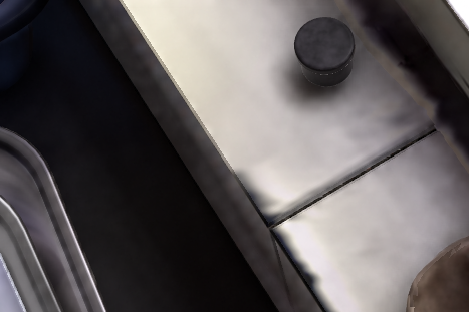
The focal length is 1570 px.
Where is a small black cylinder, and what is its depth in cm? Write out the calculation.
Position in the image: (329, 63)
Edge pixels: (324, 17), (324, 87)
Size in pixels = 87 − 17 = 70 px
Physical size ≈ 1.5 cm
Distance = focal length × physical size ÷ size in pixels = 1570 × 1.5 ÷ 70 = 33.6 cm
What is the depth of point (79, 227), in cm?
44.1
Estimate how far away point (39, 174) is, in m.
0.384
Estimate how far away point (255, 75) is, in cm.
34.9
